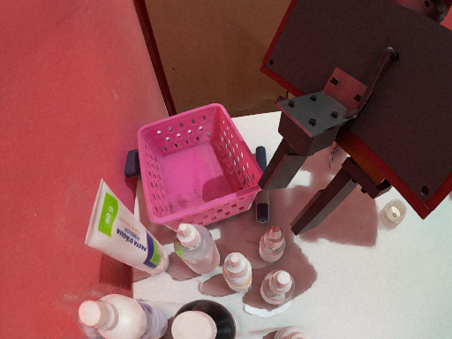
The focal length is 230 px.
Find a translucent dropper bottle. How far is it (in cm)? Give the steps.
Position in the image: (203, 256)
Edge pixels: (182, 261), (213, 240)
Size in the image = √((213 - 182)² + (261 - 240)²) = 37 px
True size ≈ 3.3 cm
Distance from the camera = focal length × true size / size in the image = 230 × 3.3 / 37 = 20.5 cm
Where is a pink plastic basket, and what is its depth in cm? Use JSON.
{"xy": [174, 192], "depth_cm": 30.1}
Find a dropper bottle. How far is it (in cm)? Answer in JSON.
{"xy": [232, 282], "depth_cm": 17.9}
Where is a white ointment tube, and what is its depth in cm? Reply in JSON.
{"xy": [118, 243], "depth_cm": 16.1}
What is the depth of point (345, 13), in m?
0.102
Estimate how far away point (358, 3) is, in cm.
9.3
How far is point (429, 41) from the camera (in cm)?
6.8
